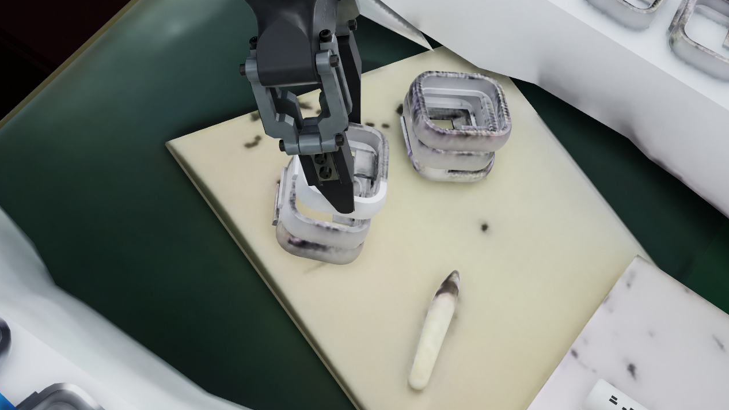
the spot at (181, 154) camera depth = 1025 millimetres
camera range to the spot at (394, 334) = 995 millimetres
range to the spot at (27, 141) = 1008 millimetres
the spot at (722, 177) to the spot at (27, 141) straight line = 354 millimetres
